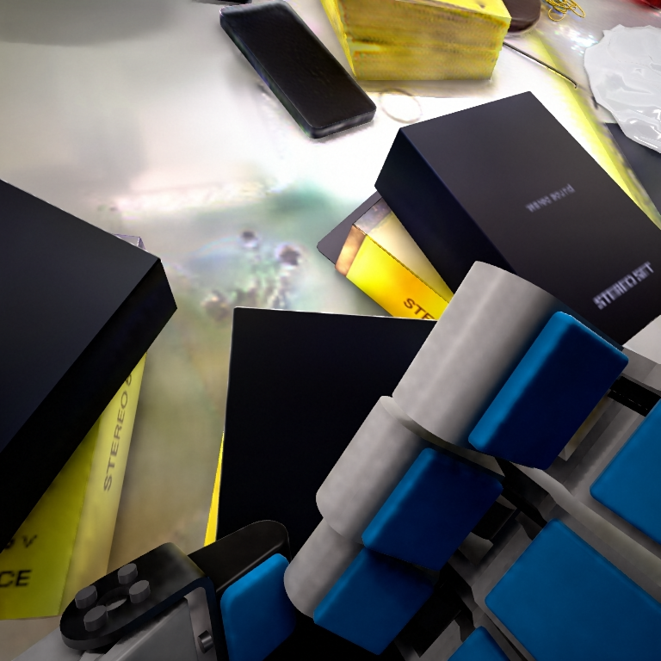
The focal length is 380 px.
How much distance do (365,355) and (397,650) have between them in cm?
10.1

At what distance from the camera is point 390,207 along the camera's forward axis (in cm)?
26.0

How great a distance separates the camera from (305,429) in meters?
0.143

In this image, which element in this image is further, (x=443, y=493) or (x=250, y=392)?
(x=250, y=392)

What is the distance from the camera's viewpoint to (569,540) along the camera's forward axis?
0.218 feet

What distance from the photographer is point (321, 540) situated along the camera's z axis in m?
0.086

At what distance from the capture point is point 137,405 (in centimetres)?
23.2

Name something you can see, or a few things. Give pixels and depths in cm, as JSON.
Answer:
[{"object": "black phone", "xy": [325, 81], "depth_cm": 36.9}]

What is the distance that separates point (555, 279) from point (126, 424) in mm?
250

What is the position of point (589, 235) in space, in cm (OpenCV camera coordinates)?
(15.3, -5.6, 22.2)

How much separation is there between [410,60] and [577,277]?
32.5 centimetres

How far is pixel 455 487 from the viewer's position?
67mm

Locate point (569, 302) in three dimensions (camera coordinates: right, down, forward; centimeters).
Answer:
(12.6, -1.5, 19.8)

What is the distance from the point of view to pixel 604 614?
6.2cm

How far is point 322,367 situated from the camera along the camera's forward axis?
0.507 feet

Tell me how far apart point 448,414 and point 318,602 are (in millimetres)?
63

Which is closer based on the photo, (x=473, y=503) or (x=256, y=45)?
(x=473, y=503)

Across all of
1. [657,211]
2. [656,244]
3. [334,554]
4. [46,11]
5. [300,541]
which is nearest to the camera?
[334,554]
